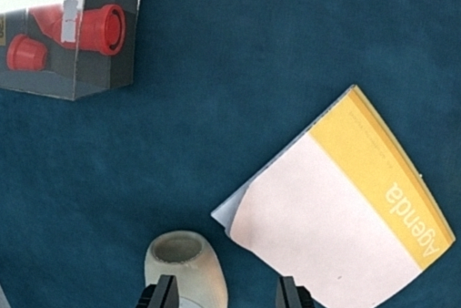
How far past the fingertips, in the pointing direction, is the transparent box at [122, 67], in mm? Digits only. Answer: 70
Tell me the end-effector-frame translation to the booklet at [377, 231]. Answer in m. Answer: right 0.125 / down 0.023 / forward 0.092
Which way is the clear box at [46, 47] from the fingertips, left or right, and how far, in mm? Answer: left 89
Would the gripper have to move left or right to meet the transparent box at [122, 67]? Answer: left
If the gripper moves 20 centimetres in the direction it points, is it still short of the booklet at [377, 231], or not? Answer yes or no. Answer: no
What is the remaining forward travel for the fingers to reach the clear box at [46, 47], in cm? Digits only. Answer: 1.6
